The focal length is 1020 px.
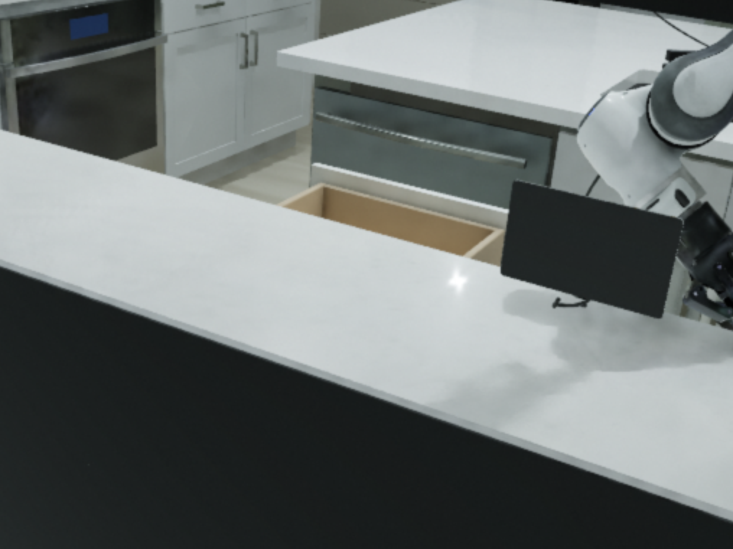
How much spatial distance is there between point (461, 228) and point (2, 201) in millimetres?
824

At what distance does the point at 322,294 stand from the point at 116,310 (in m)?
0.44

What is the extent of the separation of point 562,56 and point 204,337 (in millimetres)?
2159

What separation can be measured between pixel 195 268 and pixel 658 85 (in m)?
0.65

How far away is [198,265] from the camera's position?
140.9 cm

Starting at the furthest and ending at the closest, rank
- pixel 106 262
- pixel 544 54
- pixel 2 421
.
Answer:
pixel 544 54 > pixel 106 262 > pixel 2 421

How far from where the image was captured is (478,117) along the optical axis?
249.4 cm

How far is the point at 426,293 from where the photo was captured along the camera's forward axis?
1381 mm

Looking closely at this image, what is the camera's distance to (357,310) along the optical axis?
4.325 feet

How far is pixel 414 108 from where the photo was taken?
256.0 cm

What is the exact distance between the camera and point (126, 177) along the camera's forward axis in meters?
1.71

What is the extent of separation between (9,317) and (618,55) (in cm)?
227.6

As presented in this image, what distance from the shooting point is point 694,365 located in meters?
1.25

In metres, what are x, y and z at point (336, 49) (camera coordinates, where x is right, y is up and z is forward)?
(-0.078, 0.595, 2.716)

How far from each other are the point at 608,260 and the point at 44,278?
56.2 centimetres

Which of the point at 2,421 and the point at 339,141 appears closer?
the point at 2,421

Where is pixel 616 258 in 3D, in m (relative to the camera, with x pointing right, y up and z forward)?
(0.170, 0.011, 0.691)

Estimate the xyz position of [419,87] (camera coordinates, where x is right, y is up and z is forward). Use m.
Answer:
(0.127, 0.454, 2.480)

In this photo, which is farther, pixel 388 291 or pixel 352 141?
pixel 352 141

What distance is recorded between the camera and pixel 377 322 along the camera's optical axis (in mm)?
1292

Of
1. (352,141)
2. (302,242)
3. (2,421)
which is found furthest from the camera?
(352,141)

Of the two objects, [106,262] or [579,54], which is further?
[579,54]

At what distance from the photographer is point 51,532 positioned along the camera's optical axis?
1.11 m
